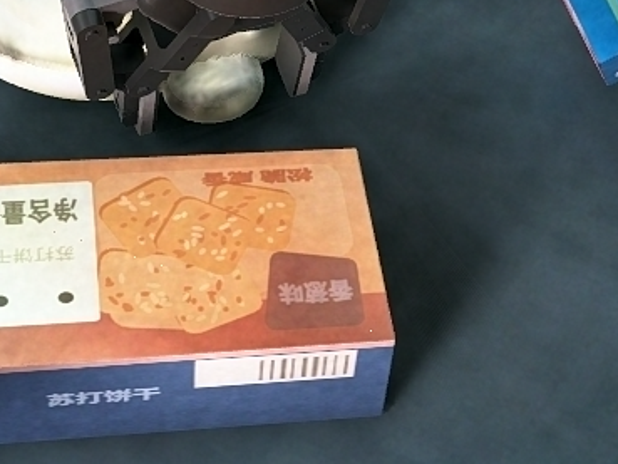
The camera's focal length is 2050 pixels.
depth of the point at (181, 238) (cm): 78.3
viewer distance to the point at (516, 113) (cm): 90.2
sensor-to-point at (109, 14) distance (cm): 78.2
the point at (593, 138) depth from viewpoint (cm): 89.6
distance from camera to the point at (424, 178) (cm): 87.8
